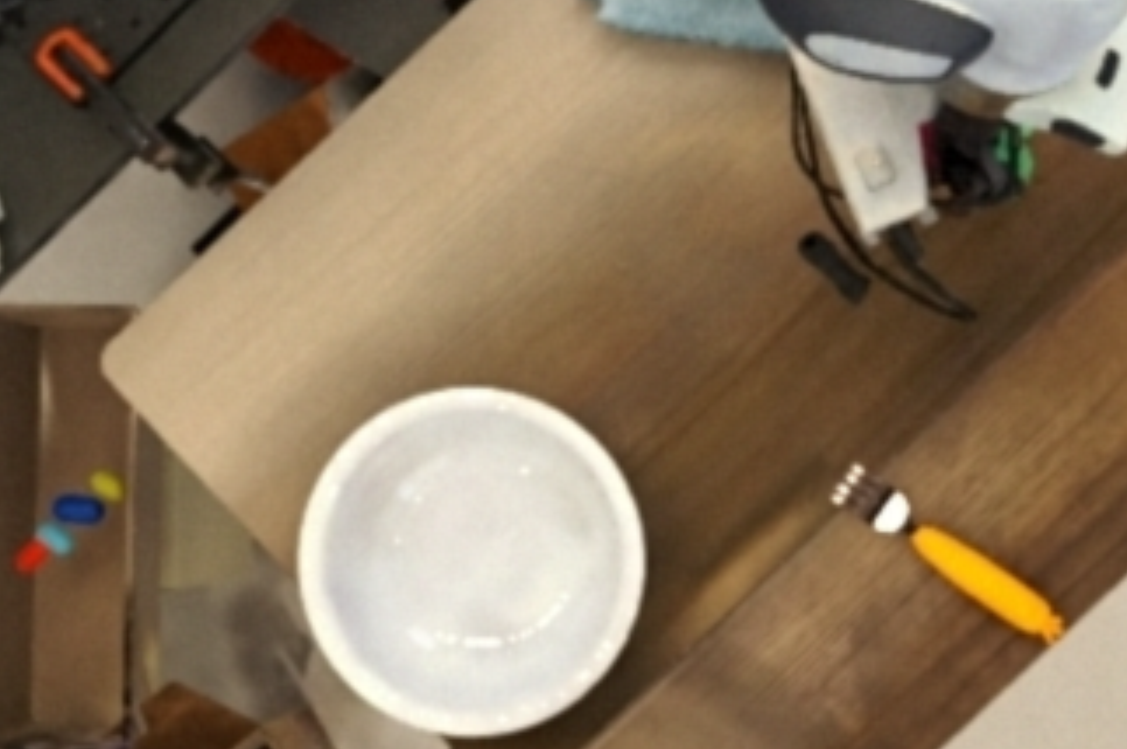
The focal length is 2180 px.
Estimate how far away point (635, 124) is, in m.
1.387
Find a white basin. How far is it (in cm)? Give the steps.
Position in the image: (446, 575)
Edges: (297, 561), (644, 561)
Size in pixels = 644 - 297 = 347 px
Physical size ≈ 21.0 cm
Depth = focal length · physical size / size in pixels = 2180 · 21.0 / 347 = 131.9 cm
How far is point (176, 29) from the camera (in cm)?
136.2
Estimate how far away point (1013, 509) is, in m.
1.252
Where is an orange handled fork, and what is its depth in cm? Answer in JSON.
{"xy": [978, 575], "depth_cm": 123.4}
